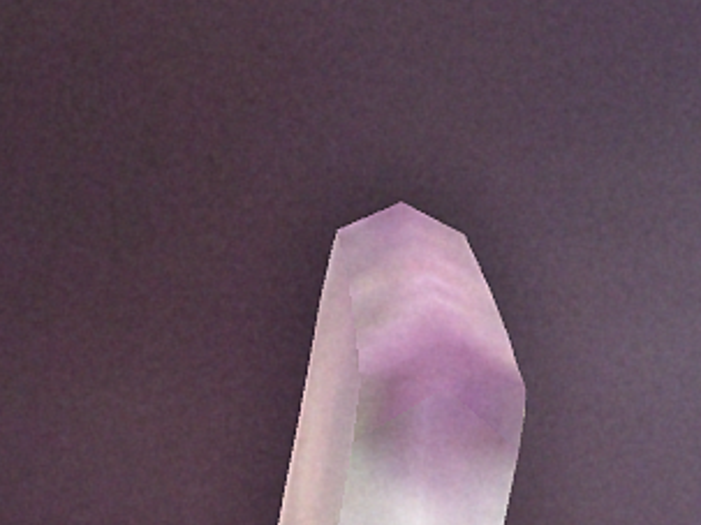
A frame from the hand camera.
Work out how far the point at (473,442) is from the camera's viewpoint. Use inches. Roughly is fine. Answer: 3 in
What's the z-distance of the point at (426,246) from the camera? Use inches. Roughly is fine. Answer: 3 in
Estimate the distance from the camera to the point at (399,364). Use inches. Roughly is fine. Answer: 3 in
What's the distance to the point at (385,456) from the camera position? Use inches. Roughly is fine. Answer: 3 in
